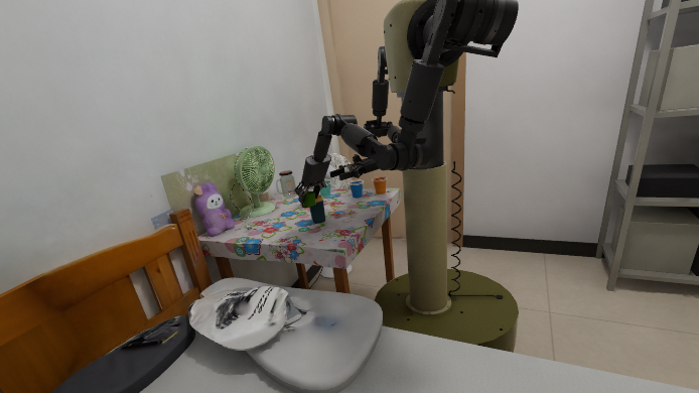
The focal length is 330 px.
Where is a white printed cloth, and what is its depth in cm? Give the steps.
Position in the image: (208, 314)
Edge pixels: (190, 324), (286, 314)
Apparent size = sqrt((286 - 190)**2 + (324 - 314)**2) = 97 px
True size ~ 31.6 cm
Distance from the camera = focal length * true size / apparent size = 330 * 31.6 / 97 = 107.5 cm
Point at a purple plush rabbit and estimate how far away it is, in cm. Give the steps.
Position in the image: (214, 206)
Edge pixels: (201, 185), (222, 231)
Apparent size = sqrt((222 - 201)**2 + (231 - 185)**2) = 51 px
True size ~ 22.0 cm
Distance from the camera = focal length * true size / apparent size = 330 * 22.0 / 51 = 142.4 cm
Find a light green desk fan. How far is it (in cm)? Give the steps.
Position in the image: (259, 175)
Edge pixels: (251, 147), (260, 215)
Apparent size = sqrt((260 - 251)**2 + (215 - 147)**2) = 69 px
True size ~ 32.9 cm
Distance from the camera = focal length * true size / apparent size = 330 * 32.9 / 69 = 157.3 cm
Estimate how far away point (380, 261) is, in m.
2.575
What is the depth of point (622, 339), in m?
1.557
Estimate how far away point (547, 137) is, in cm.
206.9
